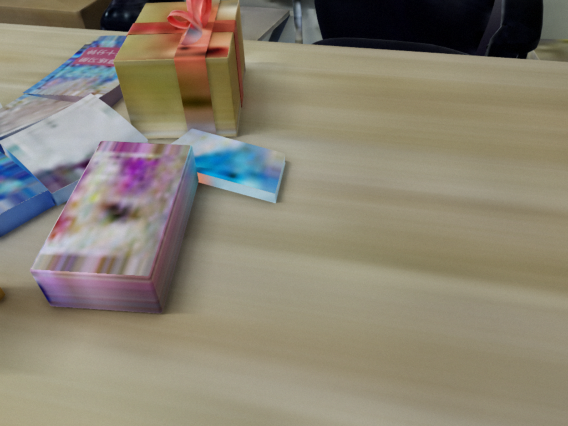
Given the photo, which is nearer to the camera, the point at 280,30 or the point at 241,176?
the point at 241,176

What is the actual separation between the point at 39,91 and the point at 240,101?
0.325m

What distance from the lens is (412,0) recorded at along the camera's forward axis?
4.926ft

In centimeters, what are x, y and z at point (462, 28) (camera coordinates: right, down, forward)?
(53.4, -55.4, 146.0)

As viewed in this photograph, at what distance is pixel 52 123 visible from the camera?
67.6 centimetres

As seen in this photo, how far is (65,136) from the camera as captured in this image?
65.0 centimetres

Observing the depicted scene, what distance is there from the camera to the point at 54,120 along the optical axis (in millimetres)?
683

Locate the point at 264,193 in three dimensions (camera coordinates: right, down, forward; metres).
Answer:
(-0.023, -0.023, 0.578)

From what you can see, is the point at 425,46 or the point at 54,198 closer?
the point at 54,198

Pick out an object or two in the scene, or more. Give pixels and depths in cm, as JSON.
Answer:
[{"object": "small patterned box", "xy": [122, 187], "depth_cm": 52.5}, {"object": "blue notepad", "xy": [256, 168], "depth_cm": 60.7}]

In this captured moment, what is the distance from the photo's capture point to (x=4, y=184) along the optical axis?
0.576m

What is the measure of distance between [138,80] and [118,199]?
0.194 m

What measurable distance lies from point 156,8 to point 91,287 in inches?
18.43

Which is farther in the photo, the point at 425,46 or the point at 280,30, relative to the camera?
the point at 280,30

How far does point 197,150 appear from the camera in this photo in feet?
2.092

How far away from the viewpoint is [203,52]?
0.610 meters

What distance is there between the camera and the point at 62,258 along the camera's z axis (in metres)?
0.452

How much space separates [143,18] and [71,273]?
0.427 m
